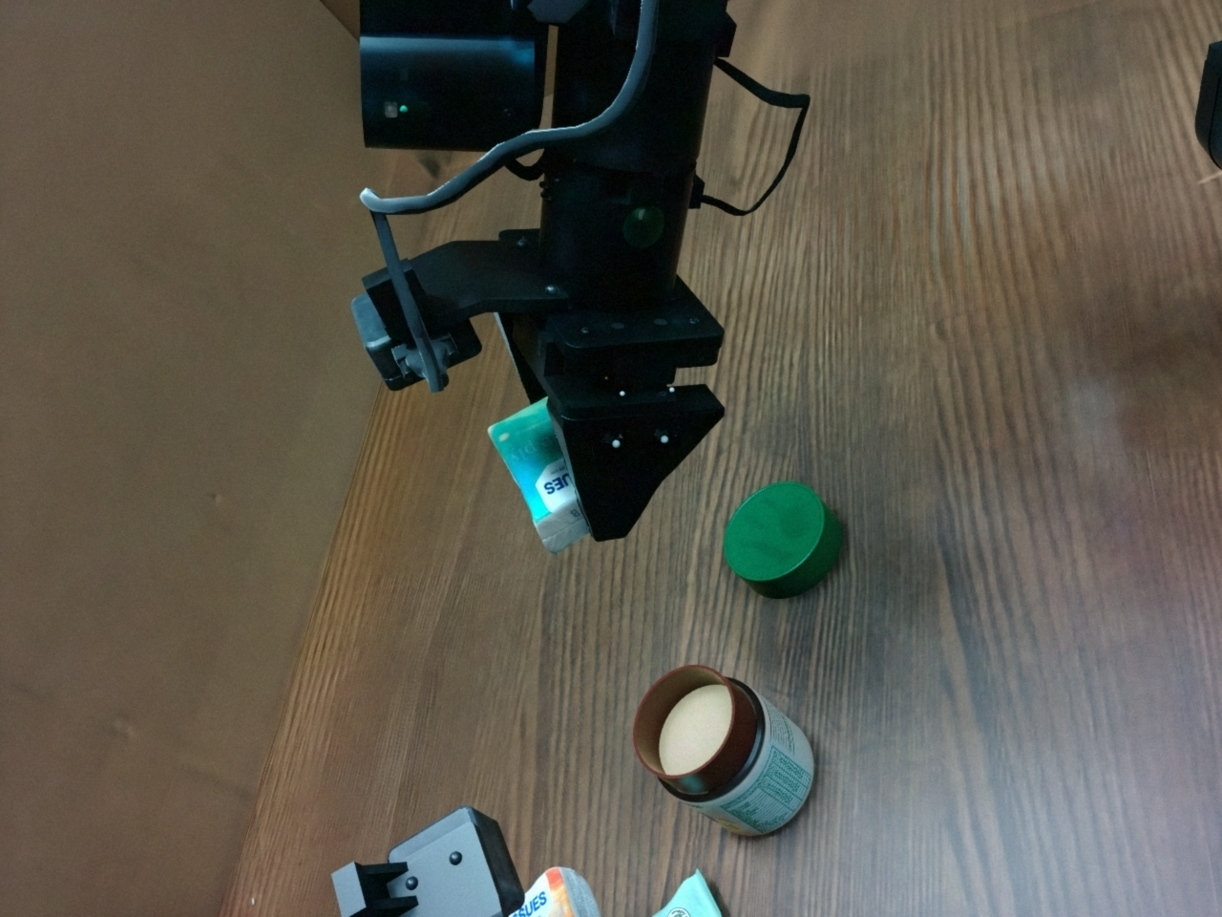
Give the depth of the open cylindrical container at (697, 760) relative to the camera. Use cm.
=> Somewhere near 58.4 cm.
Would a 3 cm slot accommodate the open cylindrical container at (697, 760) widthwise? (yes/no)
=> No.
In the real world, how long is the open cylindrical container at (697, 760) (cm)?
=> close to 9.8 cm
